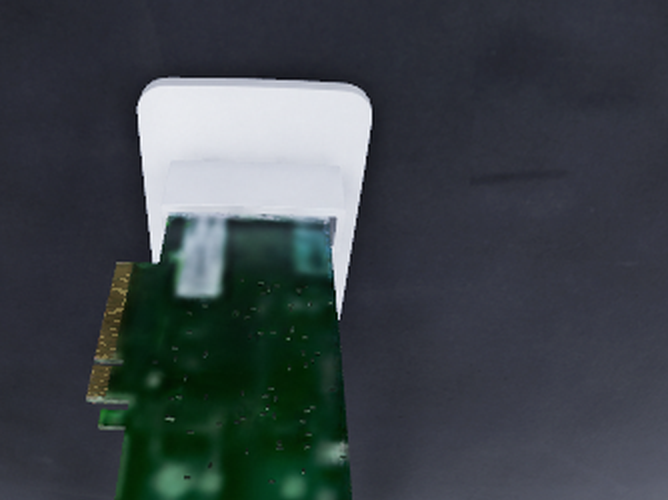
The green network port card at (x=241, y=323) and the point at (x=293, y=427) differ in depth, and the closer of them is the point at (x=293, y=427).
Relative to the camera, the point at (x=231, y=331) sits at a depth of 17.5 centimetres.
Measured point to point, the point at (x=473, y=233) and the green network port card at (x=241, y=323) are 12.5 centimetres apart.
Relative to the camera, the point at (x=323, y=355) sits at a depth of 17.2 centimetres.
